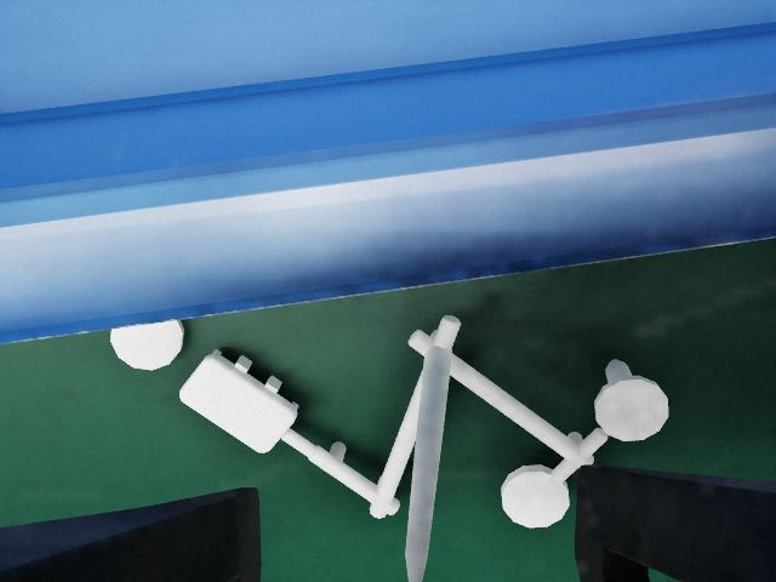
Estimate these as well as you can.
Tell me the horizontal and vertical moves to align the end effector with the point at column 605, row 36.
A. 1.5 inches to the right, 2.9 inches down B. 1.5 inches to the right, 2.9 inches up C. 1.5 inches to the left, 2.9 inches down D. 1.5 inches to the left, 2.9 inches up
=> B
State whether the point at column 507, row 414 appears left or right of the gripper.
A. right B. left
=> A
How deep is the point at column 507, row 414 relative to the fingertips, in the gripper's pointing direction?
A. 2.1 inches B. 1.3 inches
=> A
